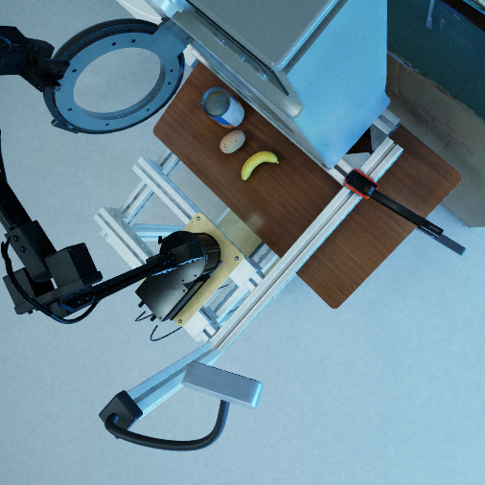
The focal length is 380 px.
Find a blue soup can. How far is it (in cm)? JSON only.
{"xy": [227, 109], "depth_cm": 77.5}
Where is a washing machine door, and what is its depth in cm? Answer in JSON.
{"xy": [134, 67], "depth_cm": 66.7}
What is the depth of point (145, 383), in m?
0.59
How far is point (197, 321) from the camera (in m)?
0.81
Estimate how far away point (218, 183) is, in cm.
86.3
